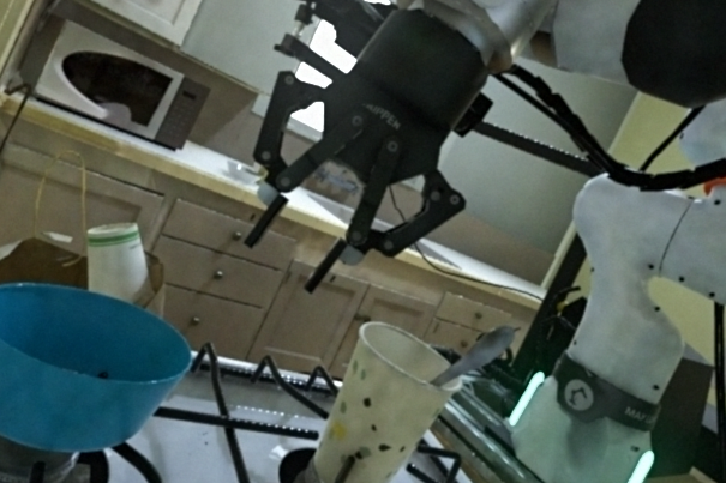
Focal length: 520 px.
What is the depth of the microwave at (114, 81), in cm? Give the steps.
True span ~ 25.1 cm
Edge pixels: (95, 122), (130, 49)
Span in pixels = sqrt((130 - 95)**2 + (122 - 49)**2) = 81 px
Distance = focal length * true span / span in pixels = 520 * 25.1 / 81 = 161.1 cm
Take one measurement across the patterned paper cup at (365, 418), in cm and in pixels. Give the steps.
True span ~ 13.1 cm
Edge pixels: (321, 478), (422, 342)
Span in pixels = sqrt((422 - 321)**2 + (478 - 342)**2) = 169 px
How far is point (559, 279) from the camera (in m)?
0.95
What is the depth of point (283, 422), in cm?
47.7
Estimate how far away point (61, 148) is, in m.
1.48
